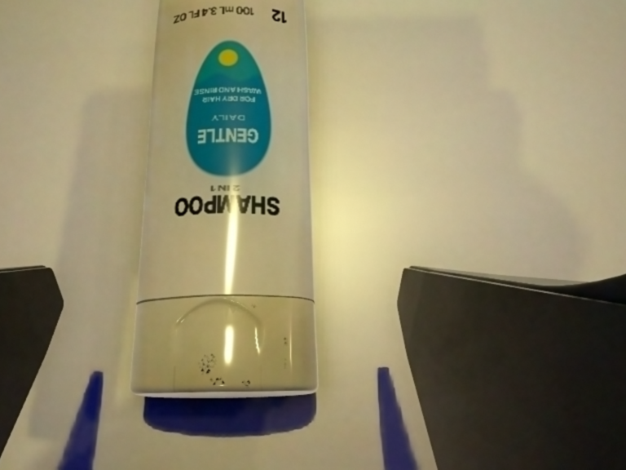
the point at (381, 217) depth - 0.18 meters
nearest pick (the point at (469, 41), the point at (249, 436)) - the point at (249, 436)
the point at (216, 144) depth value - 0.15 meters
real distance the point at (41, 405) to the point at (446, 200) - 0.13 meters
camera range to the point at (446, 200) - 0.18 meters
